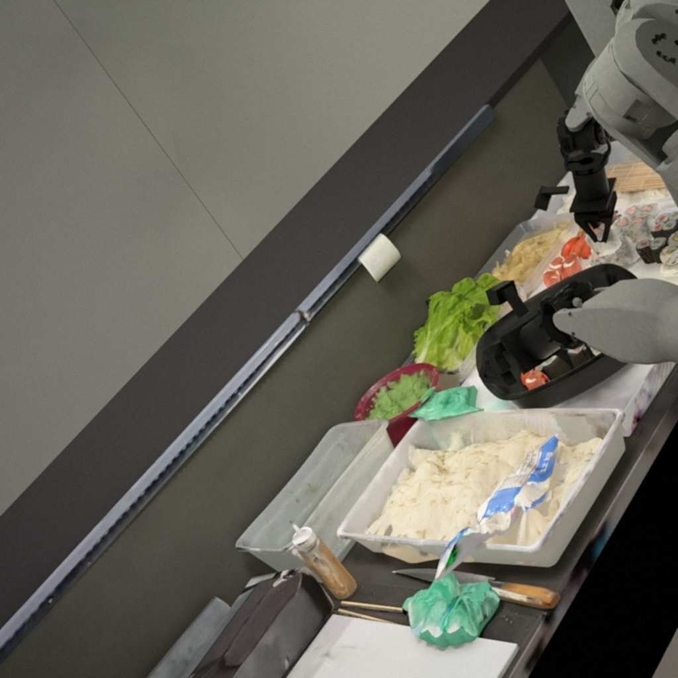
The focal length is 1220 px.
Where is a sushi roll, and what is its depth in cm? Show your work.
Pixel: (604, 250)
Endpoints: (589, 246), (619, 239)
Span in the image = sqrt((619 - 589)**2 + (246 - 239)**2) = 31 px
Physical span ~ 5.4 cm
Depth = focal length * physical span / span in the image = 1220 * 5.4 / 31 = 212.5 cm
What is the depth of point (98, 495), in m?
2.068
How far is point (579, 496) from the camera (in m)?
1.770
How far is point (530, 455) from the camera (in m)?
1.902
